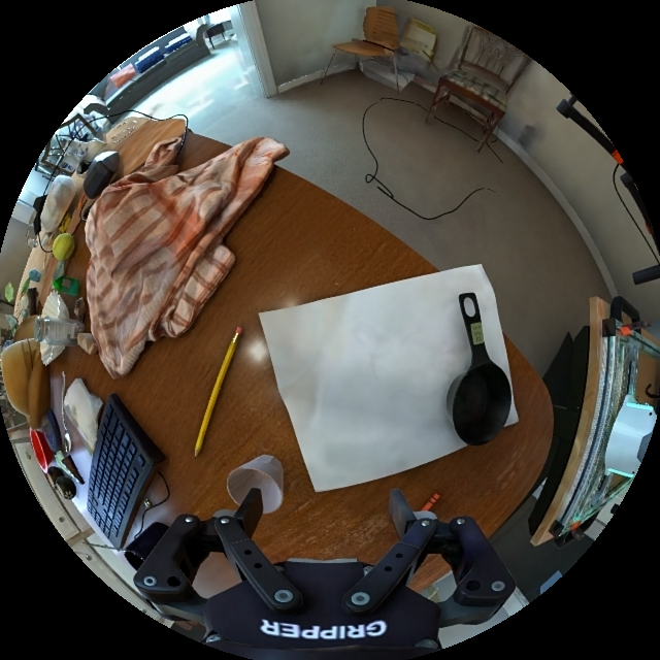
### how far the yellow pencil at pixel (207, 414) from gripper fingers
17.4 cm

### how far forward along the gripper's pointing direction is the black keyboard at pixel (117, 442) relative to the finger tips
8.6 cm

### Compute the distance along the gripper's forward axis from the finger tips to the black measuring cup at pixel (491, 401).
8.4 cm

